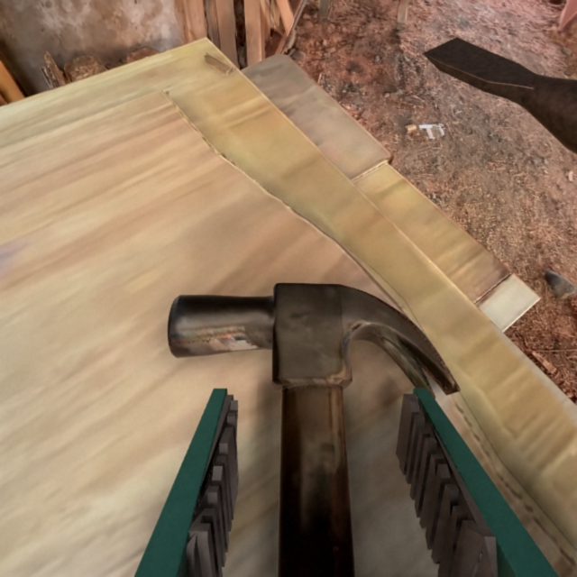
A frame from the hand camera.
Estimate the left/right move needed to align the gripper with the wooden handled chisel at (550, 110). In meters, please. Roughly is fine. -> right: 0.10
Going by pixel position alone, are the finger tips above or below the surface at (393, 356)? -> Below
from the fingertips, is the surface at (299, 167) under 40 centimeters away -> Yes
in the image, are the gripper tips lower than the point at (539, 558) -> No
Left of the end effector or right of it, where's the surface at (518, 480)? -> right
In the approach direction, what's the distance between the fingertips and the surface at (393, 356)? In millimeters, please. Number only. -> 63
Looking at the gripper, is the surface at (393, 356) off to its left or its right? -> right
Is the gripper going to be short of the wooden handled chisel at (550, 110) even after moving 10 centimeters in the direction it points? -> No
